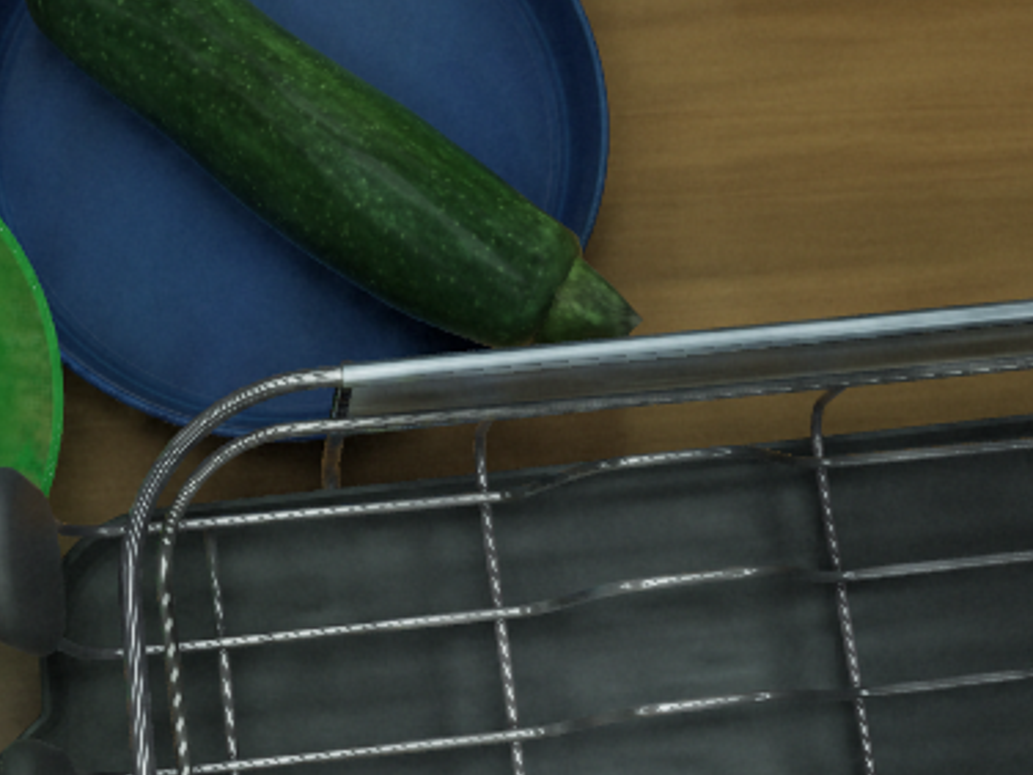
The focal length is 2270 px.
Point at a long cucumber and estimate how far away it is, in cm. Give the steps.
Location: (421, 232)
Endpoints: (270, 227), (372, 85)
Size in the image = sqrt((372 - 270)^2 + (227 - 85)^2) = 175 px
Physical size: about 4.8 cm
Distance from the camera = focal length * physical size / size in the image = 2270 * 4.8 / 175 = 62.3 cm
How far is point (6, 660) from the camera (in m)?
0.61
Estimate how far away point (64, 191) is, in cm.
63.8
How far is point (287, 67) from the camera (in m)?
0.60
